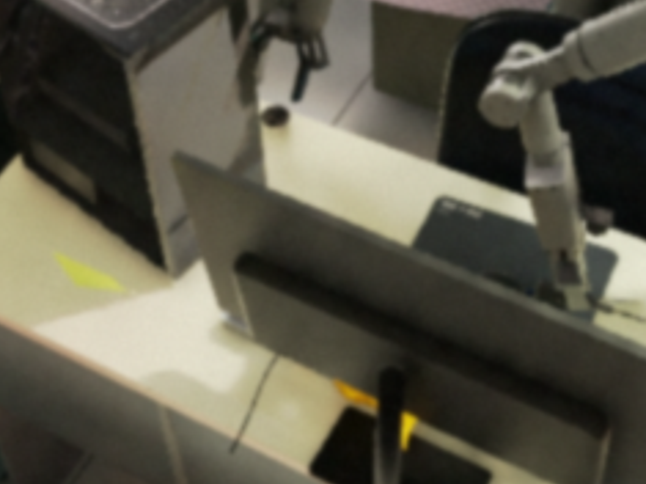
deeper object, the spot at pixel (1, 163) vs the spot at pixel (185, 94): The spot at pixel (1, 163)
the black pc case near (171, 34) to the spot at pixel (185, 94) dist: 0.10 meters
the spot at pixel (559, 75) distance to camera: 1.37 meters
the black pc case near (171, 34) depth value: 1.46 meters
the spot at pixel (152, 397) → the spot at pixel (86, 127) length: 0.38 meters
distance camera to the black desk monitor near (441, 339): 1.35 meters
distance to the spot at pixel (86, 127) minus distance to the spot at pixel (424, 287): 0.50 meters
